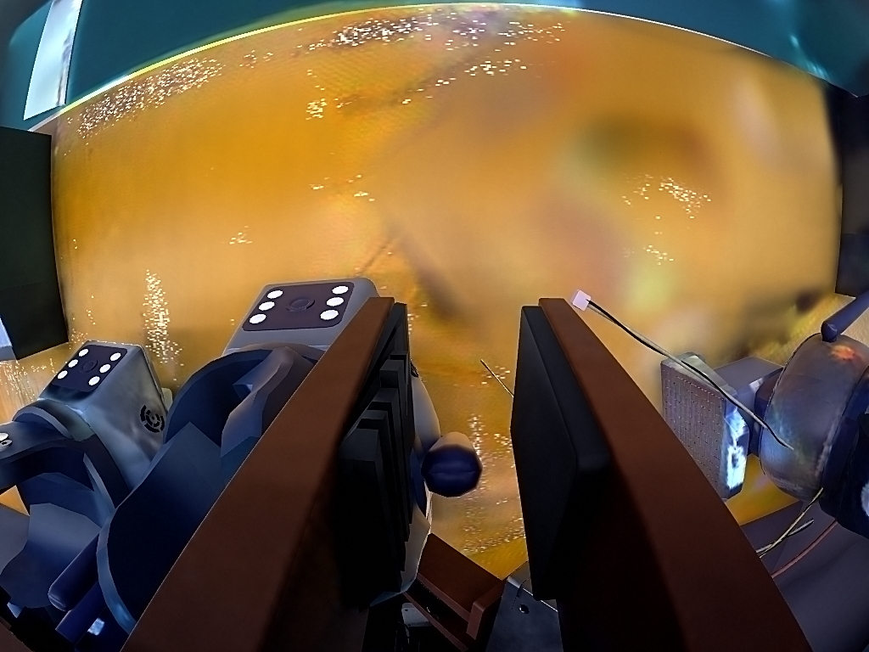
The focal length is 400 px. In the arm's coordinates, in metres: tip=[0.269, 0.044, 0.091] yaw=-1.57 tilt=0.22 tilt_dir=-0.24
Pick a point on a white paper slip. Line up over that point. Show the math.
White paper slip: at (53, 87)
Going straight down, the gripper lands at: (444, 278)
Offset right in the picture ≈ -0.349 m
Offset up in the picture ≈ 0.194 m
Picture right, in the arm's axes = (cos(yaw), sin(yaw)) = (cos(-1.57), sin(-1.57)) = (0.001, -1.000)
Picture up, in the arm's axes = (-sin(yaw), cos(yaw)) = (1.000, 0.001)
Move = offset right × picture right + offset up × picture up = -0.349 × (0.001, -1.000) + 0.194 × (1.000, 0.001) = (0.194, 0.349) m
Goal = tip + move = (0.269, 0.044) + (0.194, 0.349) = (0.463, 0.393) m
Length of the move = √(0.194² + 0.349²) = 0.399 m
Lined up to begin with (within 0.02 m)? 0.399 ≥ 0.02, so no
